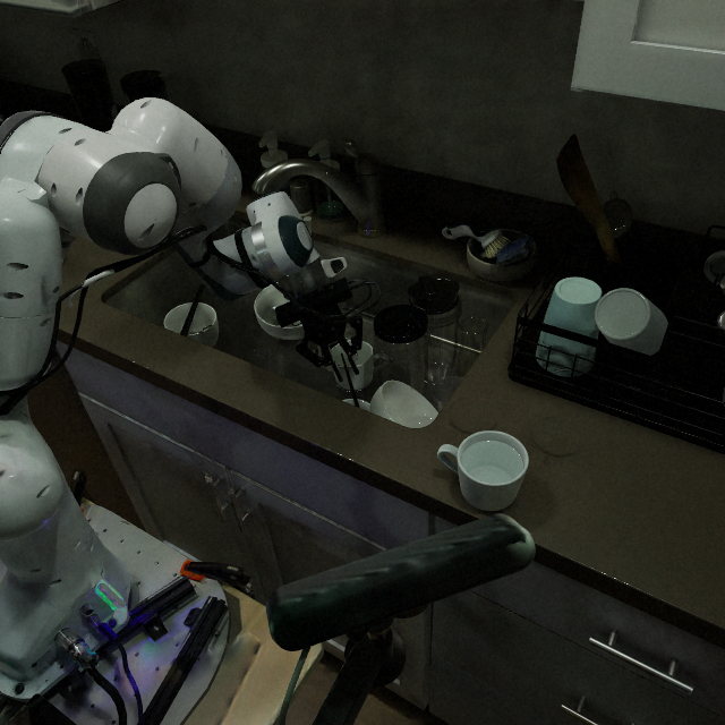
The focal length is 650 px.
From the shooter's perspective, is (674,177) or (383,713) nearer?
(674,177)

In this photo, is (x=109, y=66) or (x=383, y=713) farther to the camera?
(x=109, y=66)

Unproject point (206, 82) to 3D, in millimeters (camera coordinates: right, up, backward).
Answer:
(-366, 659, -1526)

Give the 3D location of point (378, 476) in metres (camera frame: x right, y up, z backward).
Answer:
(0.023, -0.161, -0.920)

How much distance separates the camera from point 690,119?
1035 millimetres

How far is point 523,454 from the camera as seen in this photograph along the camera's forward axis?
0.839 meters

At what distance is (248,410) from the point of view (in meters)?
1.018

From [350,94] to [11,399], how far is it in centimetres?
93.2

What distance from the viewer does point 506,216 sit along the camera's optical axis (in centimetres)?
129.2

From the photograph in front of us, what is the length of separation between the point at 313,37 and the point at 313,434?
0.829 m

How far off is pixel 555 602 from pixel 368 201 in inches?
32.27

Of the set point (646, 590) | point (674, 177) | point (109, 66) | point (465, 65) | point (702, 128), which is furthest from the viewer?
point (109, 66)

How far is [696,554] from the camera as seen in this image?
797mm

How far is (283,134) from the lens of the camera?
1499 millimetres

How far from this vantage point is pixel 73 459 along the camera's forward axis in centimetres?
170.0

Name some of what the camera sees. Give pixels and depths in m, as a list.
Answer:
- clear jar (414, 364): 1.148 m
- white mug (482, 472): 0.838 m
- black dish rack (674, 383): 1.004 m
- faucet (367, 187): 1.291 m

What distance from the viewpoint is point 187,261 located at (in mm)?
952

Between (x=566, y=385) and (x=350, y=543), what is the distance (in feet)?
1.471
